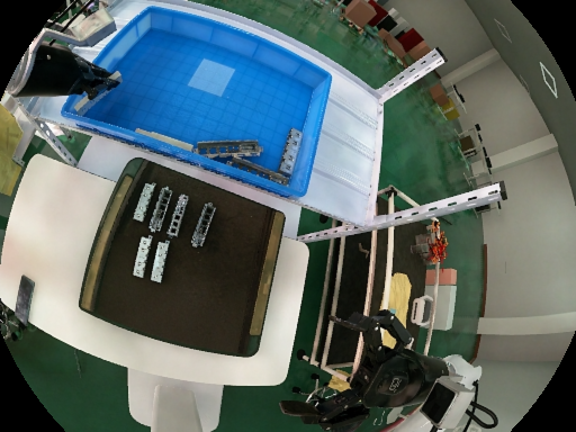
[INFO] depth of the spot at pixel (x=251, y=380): 0.605 meters
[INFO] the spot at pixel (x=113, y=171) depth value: 0.593 meters
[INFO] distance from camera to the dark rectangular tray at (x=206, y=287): 0.583 meters
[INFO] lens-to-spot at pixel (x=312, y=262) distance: 1.567 meters
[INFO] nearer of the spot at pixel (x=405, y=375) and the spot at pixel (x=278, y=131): the spot at pixel (x=405, y=375)
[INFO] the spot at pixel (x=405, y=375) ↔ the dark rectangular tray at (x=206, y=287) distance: 0.561 meters
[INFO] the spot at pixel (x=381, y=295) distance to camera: 1.002 meters
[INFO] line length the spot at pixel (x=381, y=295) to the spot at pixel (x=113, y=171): 1.350 meters
